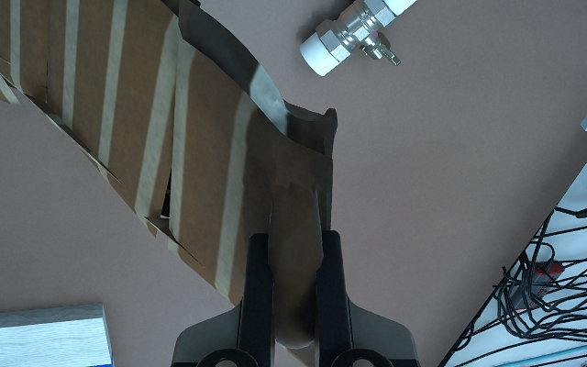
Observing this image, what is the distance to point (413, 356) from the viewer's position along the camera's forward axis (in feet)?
0.37

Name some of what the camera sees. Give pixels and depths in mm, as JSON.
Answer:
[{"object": "pipe fitting", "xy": [357, 25], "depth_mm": 440}]

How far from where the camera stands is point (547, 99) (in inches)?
22.94

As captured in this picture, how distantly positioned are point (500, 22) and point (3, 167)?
0.45 m

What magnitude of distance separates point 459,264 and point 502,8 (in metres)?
0.39

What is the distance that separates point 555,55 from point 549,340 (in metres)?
0.70

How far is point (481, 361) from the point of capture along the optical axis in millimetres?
1075

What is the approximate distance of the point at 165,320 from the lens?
74.0 centimetres

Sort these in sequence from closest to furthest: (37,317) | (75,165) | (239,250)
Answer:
(239,250) < (75,165) < (37,317)

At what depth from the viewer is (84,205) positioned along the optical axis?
0.56 meters

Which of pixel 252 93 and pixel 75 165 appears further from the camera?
pixel 75 165

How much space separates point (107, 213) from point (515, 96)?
0.42 m

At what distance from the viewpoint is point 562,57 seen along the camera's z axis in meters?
0.55

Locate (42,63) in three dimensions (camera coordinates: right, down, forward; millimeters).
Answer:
(-100, -48, 233)

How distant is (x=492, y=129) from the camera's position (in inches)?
23.60

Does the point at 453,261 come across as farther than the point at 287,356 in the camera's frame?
No

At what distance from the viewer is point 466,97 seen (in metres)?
0.56

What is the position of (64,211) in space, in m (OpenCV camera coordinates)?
(-0.221, 0.027, 0.564)
